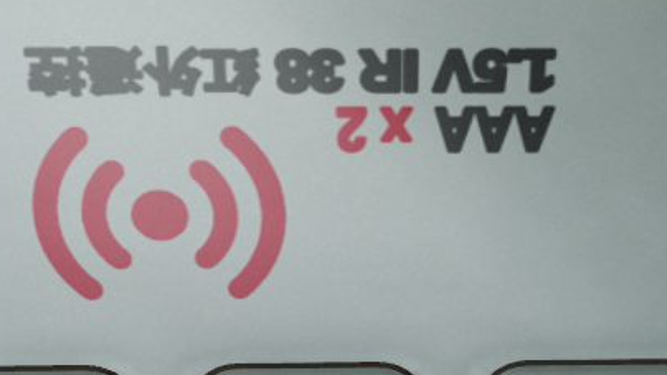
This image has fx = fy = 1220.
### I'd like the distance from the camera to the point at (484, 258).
Roughly 6 centimetres.

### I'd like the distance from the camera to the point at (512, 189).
Roughly 6 centimetres.

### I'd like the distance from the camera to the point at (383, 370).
Roughly 6 centimetres.

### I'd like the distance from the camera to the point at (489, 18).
Roughly 5 centimetres.

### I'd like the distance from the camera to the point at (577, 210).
Roughly 6 centimetres.

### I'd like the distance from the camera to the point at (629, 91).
Roughly 5 centimetres.

